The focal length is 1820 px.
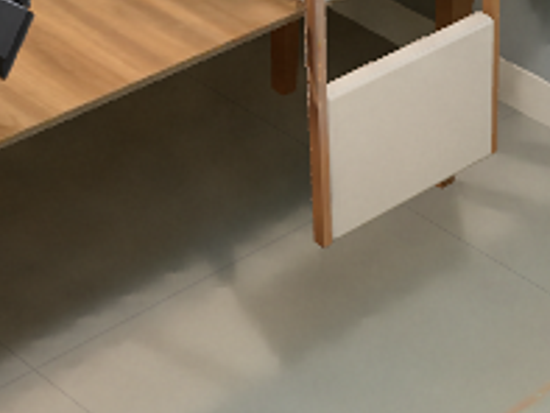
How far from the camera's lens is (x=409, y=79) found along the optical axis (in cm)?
304.0

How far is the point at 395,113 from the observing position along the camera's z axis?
119.72 inches

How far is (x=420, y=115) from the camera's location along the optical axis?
309.4 cm

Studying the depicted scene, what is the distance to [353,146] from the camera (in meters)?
2.988

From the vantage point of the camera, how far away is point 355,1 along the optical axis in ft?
14.375

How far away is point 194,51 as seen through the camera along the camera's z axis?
273.2 cm
